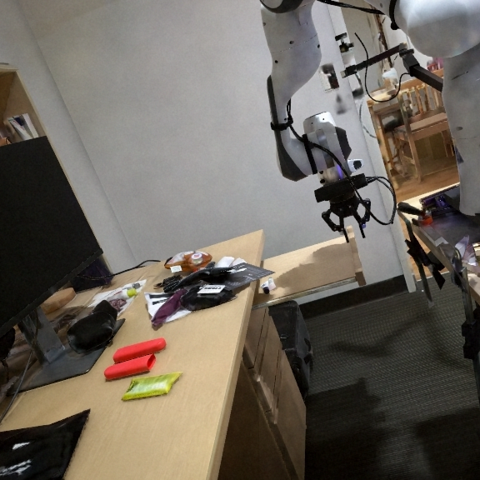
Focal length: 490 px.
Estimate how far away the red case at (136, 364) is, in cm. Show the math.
Real size ≈ 10.4 cm
Opposite edges: (104, 373), (155, 360)
Size in pixels = √((155 - 104)² + (373 - 360)²) = 53 px
Depth = focal length × real size / size in pixels = 490 × 10.4 / 53 = 96.2 cm
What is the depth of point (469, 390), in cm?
171.2
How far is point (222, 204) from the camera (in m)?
2.424
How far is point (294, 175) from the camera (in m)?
1.182
